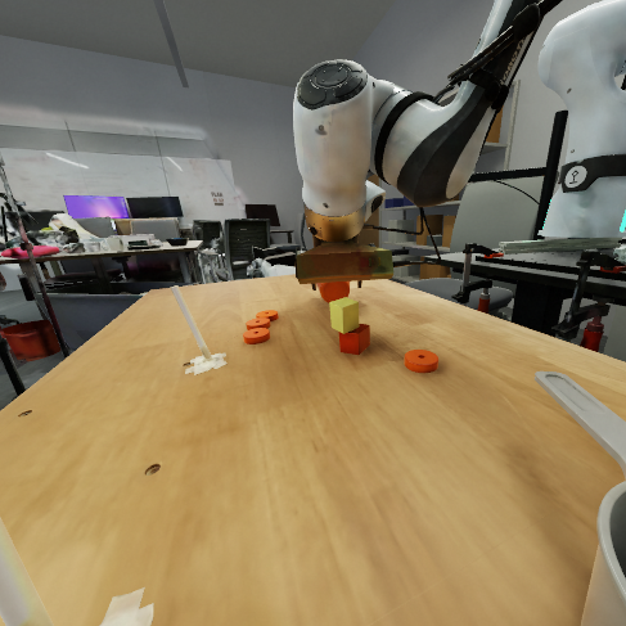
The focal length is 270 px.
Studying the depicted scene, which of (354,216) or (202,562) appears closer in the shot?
(202,562)

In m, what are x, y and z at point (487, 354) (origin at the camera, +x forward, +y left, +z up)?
(0.292, -0.212, -0.048)

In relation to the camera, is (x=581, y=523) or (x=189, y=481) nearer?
(x=581, y=523)

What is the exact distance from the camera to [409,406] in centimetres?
22.6

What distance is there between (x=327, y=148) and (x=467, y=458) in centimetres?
29.9

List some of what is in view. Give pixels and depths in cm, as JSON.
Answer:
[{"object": "red block", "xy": [355, 345], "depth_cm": 32.1}, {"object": "yellow block", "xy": [339, 319], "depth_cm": 31.6}]

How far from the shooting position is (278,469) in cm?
18.7

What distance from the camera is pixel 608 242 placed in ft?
1.833

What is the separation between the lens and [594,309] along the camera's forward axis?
352 millimetres

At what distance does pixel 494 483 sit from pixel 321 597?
11.4cm

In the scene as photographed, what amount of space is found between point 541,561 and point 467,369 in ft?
0.576

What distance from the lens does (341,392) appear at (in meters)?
0.259

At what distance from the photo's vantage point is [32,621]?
0.327 ft

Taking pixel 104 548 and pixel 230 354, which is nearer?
pixel 104 548

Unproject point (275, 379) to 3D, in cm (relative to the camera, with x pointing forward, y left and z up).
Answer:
(29.5, 3.3, -7.1)

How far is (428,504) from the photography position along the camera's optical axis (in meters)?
0.147

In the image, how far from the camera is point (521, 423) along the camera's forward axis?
19.0 cm

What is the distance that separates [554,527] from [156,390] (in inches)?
13.26
